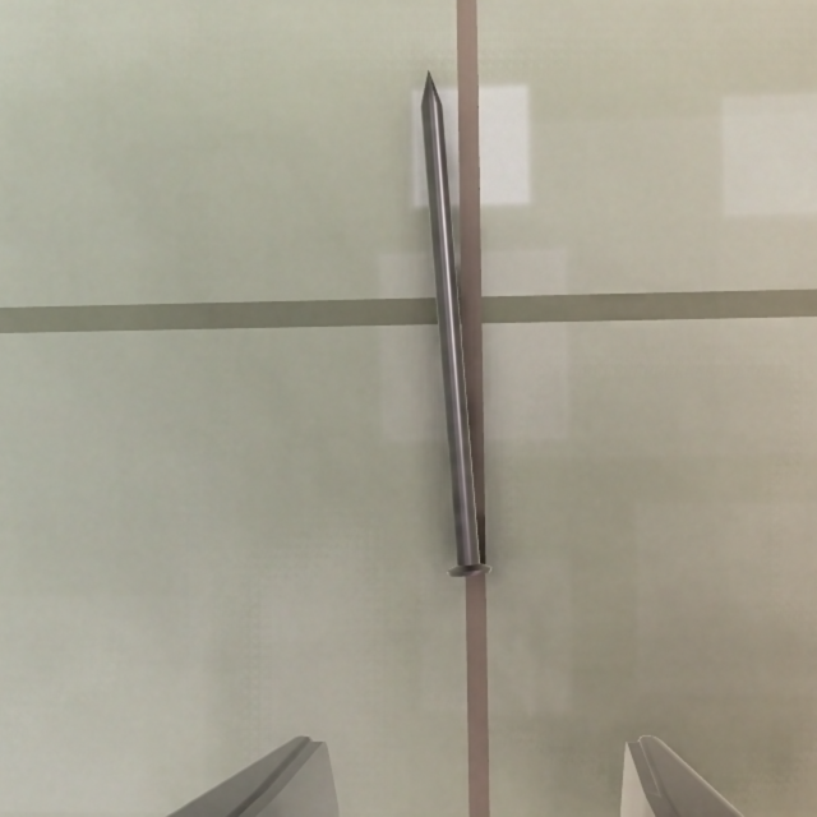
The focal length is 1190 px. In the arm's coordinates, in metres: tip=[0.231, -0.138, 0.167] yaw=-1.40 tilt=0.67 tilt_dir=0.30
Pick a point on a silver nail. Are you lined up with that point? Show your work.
Silver nail: pixel (437, 181)
Where the gripper would land if it went straight down: (554, 618)
Error right in the picture ≈ -0.017 m
Error up in the picture ≈ 0.064 m
Picture right, in the arm's axes = (cos(yaw), sin(yaw)) = (cos(-1.40), sin(-1.40)) = (0.170, -0.985)
Picture up, in the arm's axes = (-sin(yaw), cos(yaw)) = (0.985, 0.170)
Move = error right × picture right + error up × picture up = -0.017 × (0.170, -0.985) + 0.064 × (0.985, 0.170) = (0.060, 0.028) m
Goal = tip + move = (0.231, -0.138) + (0.060, 0.028) = (0.291, -0.110) m
Distance to move = √(0.060² + 0.028²) = 0.066 m
Lined up (within 0.02 m)? 0.066 ≥ 0.02, so no
